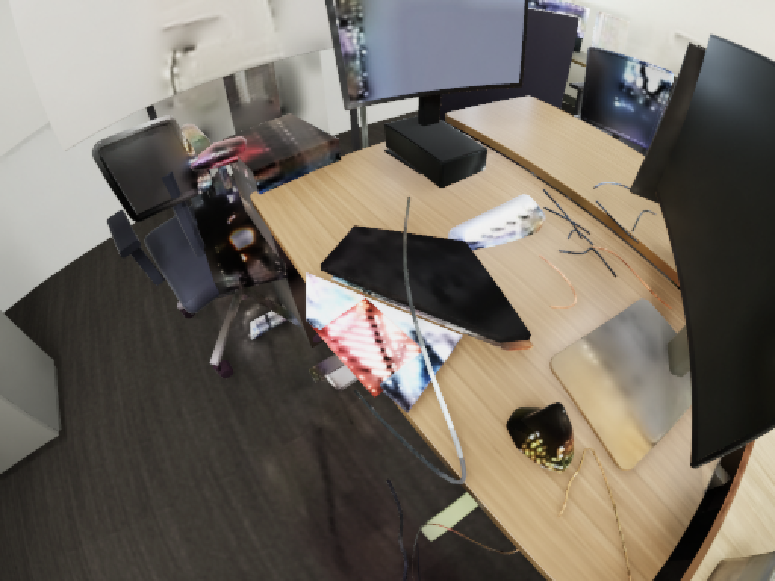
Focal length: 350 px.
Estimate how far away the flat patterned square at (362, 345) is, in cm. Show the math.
Real size ≈ 9.8 cm
Endpoints: (343, 364), (391, 320)
Size in the image = √((391 - 343)² + (364 - 320)²) = 65 px
Distance = focal length · real size / size in the image = 350 · 9.8 / 65 = 52.8 cm
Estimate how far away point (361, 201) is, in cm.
73.8
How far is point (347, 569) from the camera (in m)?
0.821
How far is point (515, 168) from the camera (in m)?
0.830
